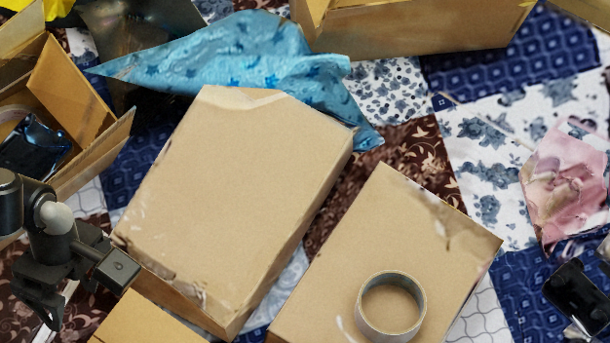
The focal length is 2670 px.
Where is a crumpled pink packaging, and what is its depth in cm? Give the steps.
Position in the image: (555, 176)
Endpoints: (551, 127), (582, 234)
Apparent size = √((582 - 551)² + (234 - 127)²) = 111 px
True size ≈ 15.1 cm
Depth = focal length · true size / apparent size = 2670 · 15.1 / 111 = 363.2 cm
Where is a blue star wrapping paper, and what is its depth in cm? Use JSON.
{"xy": [169, 65], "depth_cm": 337.0}
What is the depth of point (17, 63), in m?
3.38
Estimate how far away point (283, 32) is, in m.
3.38
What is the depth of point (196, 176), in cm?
330.7
